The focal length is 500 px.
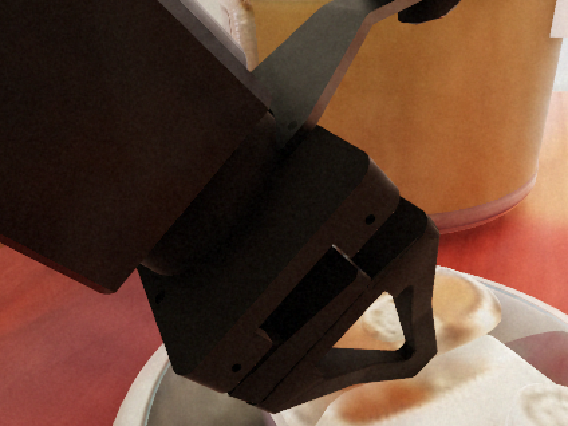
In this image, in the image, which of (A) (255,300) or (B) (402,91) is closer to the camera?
(A) (255,300)

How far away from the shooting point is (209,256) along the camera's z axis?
0.126 meters

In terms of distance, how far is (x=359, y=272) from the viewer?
0.123 meters

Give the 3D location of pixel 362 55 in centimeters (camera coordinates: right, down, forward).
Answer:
(5.3, -10.6, 35.3)

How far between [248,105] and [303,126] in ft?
0.087

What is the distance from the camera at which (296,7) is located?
36.0 centimetres

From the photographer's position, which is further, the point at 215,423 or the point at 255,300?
the point at 215,423

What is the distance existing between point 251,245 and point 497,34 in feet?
0.988

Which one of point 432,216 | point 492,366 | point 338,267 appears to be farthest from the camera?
point 432,216

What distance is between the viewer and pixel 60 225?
0.096m

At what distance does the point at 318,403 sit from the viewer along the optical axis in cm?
18.9

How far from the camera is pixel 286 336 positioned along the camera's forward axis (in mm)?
126

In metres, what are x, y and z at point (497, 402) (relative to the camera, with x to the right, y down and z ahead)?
(0.074, 0.066, 0.174)

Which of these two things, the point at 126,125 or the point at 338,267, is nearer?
the point at 126,125

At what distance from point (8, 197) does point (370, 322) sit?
0.465ft

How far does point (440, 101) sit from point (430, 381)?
0.232 m

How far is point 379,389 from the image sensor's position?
0.183 meters

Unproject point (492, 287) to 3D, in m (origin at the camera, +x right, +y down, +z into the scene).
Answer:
(0.117, 0.043, 0.289)

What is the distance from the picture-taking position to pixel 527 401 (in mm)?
157

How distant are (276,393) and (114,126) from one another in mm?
77

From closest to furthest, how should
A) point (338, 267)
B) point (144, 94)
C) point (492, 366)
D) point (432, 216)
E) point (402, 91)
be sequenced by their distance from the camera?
1. point (144, 94)
2. point (338, 267)
3. point (492, 366)
4. point (402, 91)
5. point (432, 216)

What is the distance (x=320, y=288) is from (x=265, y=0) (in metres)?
0.306

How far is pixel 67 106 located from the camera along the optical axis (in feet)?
0.288
